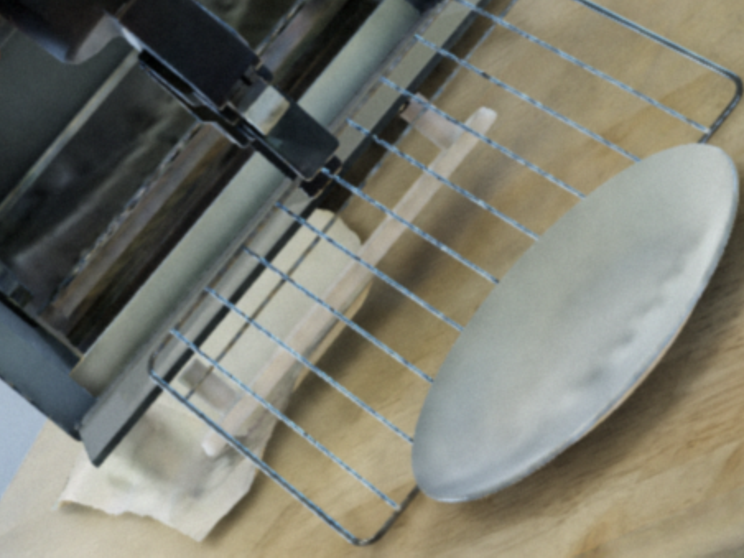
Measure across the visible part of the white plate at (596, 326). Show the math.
Real size ≈ 17.0 cm
Opposite edges: (416, 484), (734, 166)
Size in the image = √((734 - 416)² + (484 - 166)²) = 450 px
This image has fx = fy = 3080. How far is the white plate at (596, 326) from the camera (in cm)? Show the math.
Depth = focal length · real size / size in the image = 3080 · 17.0 / 450 = 116.4 cm
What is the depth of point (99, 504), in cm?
151.4
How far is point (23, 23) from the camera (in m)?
1.32
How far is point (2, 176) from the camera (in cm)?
175.0
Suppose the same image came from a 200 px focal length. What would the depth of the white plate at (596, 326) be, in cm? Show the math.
Depth = focal length · real size / size in the image = 200 · 17.0 / 450 = 7.6 cm
